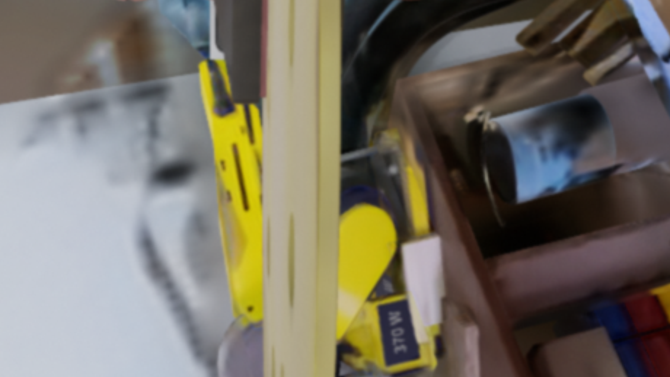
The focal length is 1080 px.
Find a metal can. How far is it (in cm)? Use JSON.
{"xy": [594, 131], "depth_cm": 133.8}
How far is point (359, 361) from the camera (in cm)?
140.9
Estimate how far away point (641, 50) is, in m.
1.312
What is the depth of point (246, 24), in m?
0.161
